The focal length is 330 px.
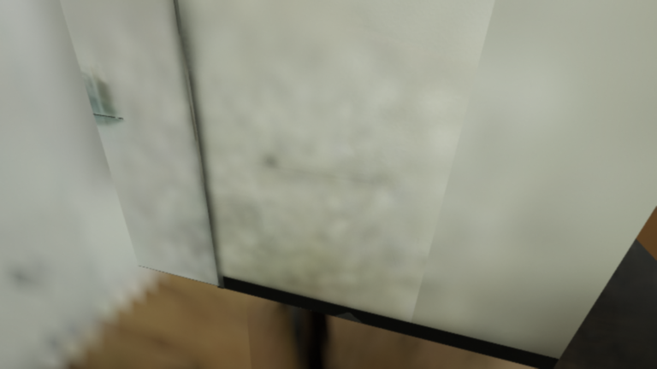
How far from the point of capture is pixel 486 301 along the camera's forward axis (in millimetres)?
1890

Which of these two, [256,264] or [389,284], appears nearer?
[389,284]

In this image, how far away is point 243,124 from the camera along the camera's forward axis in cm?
177.0

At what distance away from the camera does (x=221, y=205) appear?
2076mm

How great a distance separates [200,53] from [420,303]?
1.895 metres

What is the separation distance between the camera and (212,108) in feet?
5.816

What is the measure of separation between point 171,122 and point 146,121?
6.81 inches

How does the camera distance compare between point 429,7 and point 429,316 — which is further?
point 429,316

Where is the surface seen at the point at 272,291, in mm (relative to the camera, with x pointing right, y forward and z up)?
(-399, 2325, -765)

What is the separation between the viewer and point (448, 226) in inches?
68.26

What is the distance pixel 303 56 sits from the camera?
1525mm

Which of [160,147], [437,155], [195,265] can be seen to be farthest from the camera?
[195,265]

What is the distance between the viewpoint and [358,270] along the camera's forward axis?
6.662 feet

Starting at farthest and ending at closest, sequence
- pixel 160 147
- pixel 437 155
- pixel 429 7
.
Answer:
pixel 160 147, pixel 437 155, pixel 429 7

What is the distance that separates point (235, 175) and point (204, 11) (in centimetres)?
86.3

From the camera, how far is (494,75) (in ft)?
4.463

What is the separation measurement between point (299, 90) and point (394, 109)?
1.543 feet

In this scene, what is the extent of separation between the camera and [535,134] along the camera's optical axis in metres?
1.422

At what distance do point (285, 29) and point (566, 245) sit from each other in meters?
1.711

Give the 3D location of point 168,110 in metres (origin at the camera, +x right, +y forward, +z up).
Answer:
(-0.911, 1.854, 0.420)

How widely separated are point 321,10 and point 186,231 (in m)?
1.684

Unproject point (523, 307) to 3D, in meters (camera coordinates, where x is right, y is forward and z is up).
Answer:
(1.105, 1.845, -0.699)

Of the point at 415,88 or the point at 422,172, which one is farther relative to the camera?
the point at 422,172
